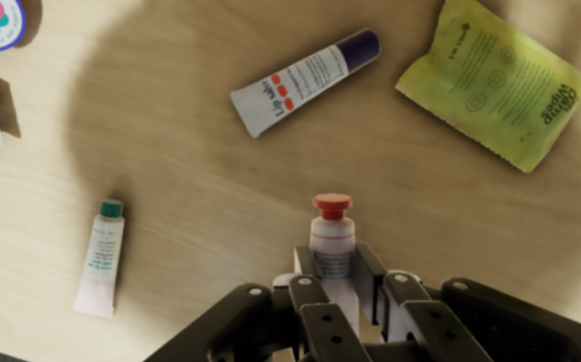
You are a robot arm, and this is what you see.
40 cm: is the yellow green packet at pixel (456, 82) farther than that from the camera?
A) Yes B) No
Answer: B
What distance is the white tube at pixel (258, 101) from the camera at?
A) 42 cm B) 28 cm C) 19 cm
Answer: C
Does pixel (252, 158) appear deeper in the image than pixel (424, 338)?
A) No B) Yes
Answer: B
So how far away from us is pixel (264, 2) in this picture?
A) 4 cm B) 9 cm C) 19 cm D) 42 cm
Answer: C
